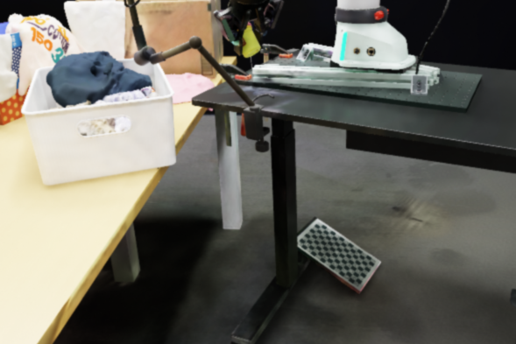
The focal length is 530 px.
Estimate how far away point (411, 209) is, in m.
2.420
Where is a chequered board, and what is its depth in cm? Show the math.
Location: (315, 248)
Edges: (300, 229), (369, 278)
Size in the image = sqrt((369 - 300)^2 + (278 - 229)^2) = 85 px
Actual size ≈ 31.5 cm
Depth = focal length * actual size / size in the image = 530 * 31.5 / 85 = 196.4 cm
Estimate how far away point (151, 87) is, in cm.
129.9
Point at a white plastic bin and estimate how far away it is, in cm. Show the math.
Location: (45, 131)
Edges: (28, 129), (172, 106)
Size in the image = sqrt((172 - 28)^2 + (129 - 106)^2) = 146 px
Actual size ≈ 27.7 cm
Depth = focal length * actual size / size in the image = 530 * 27.7 / 146 = 100.6 cm
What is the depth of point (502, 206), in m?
2.431
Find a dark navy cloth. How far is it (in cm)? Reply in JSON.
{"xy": [75, 69], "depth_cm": 123.6}
